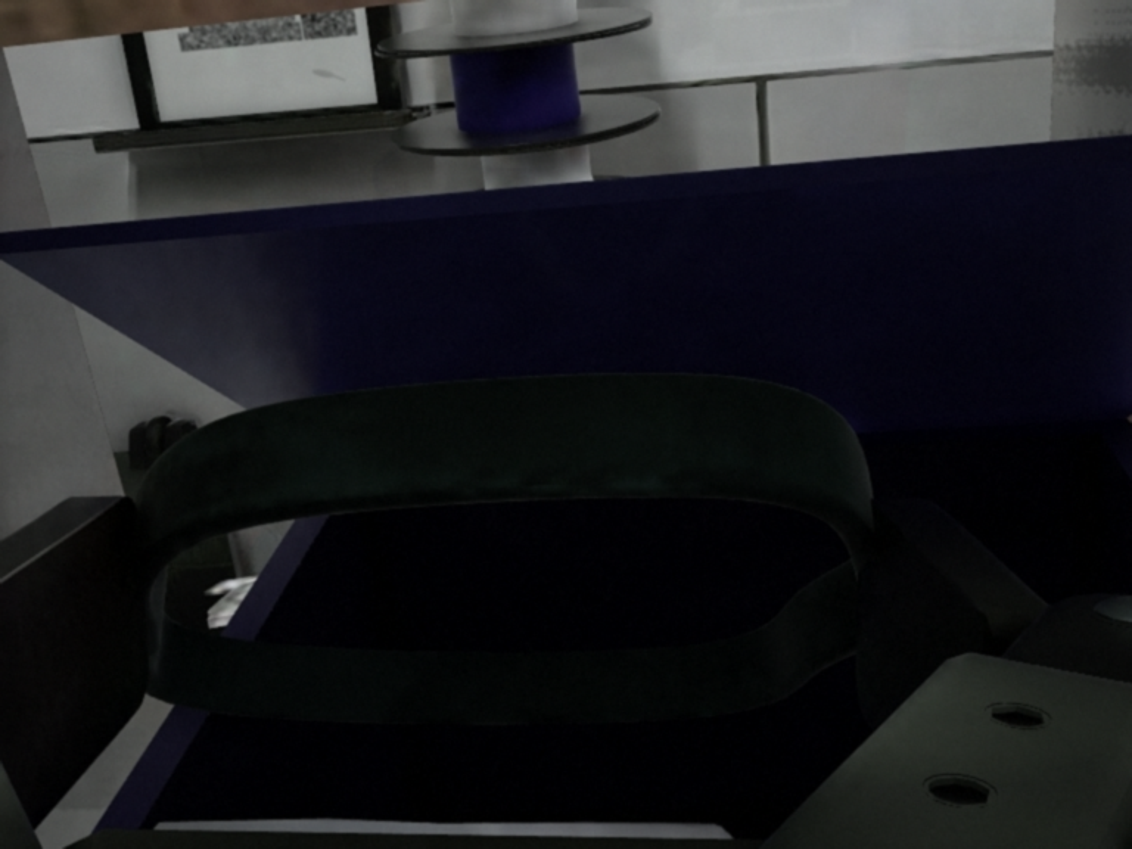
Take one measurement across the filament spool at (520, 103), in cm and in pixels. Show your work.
True size: about 7.2 cm
Endpoints: (514, 44), (525, 148)
Size in the image = sqrt((525 - 514)^2 + (148 - 44)^2) = 105 px
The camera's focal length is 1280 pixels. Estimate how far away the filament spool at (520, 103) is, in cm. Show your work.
Distance from the camera = focal length * true size / size in the image = 1280 * 7.2 / 105 = 87.8 cm
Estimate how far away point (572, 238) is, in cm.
16.7
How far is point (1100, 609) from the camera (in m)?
0.09
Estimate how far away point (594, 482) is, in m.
0.11
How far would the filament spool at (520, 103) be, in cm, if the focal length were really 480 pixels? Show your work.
Distance from the camera = focal length * true size / size in the image = 480 * 7.2 / 105 = 32.9 cm
